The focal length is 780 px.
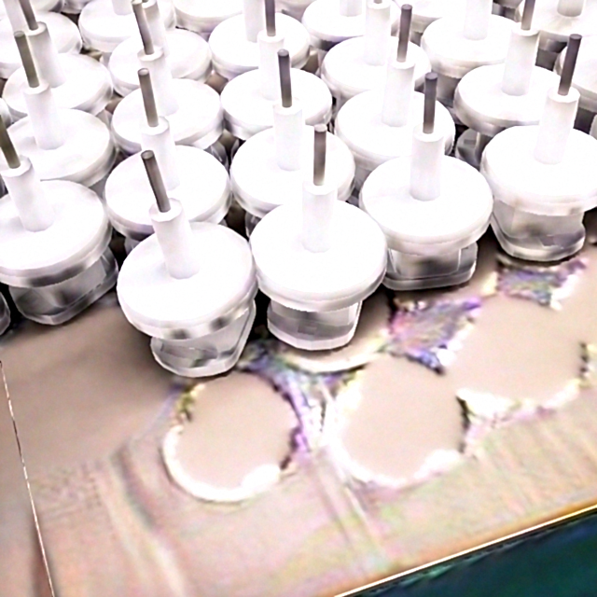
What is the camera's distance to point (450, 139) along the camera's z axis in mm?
228

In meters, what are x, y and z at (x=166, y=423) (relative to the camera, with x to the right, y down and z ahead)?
(-0.033, 0.032, 0.196)

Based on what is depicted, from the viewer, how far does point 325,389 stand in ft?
0.659

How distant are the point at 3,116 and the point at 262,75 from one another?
84mm

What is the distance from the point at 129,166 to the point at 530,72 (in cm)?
12.1

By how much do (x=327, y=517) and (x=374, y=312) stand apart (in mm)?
63

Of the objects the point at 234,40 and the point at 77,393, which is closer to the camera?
the point at 77,393

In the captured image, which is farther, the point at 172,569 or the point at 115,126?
the point at 115,126

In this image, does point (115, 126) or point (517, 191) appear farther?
point (115, 126)

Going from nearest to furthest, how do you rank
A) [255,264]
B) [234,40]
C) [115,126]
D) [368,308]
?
[255,264]
[368,308]
[115,126]
[234,40]

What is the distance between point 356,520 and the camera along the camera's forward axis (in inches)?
6.93

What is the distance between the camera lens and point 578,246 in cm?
22.5

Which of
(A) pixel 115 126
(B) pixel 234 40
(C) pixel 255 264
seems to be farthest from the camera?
(B) pixel 234 40

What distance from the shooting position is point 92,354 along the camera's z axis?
0.698 ft

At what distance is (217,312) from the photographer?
0.185m

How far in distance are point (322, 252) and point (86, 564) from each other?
0.300 ft

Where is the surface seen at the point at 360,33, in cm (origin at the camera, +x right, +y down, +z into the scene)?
(2.1, -9.1, 26.8)

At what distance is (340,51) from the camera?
0.853 feet

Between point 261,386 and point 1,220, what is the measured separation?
8.4 centimetres

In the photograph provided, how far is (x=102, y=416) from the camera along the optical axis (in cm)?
19.9

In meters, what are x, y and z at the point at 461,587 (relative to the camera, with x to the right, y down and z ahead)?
(0.035, 0.063, 0.169)

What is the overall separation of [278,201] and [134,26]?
4.49 inches

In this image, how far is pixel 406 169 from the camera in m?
0.217
